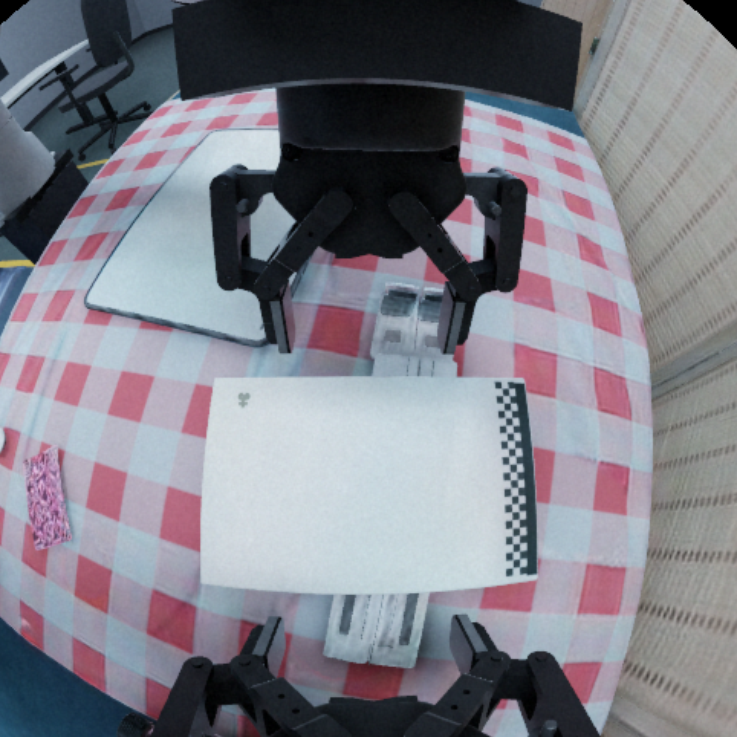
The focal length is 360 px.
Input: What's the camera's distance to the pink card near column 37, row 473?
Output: 0.226 meters
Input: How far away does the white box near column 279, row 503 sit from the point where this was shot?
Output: 0.175 meters
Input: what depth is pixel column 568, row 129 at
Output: 0.445 meters
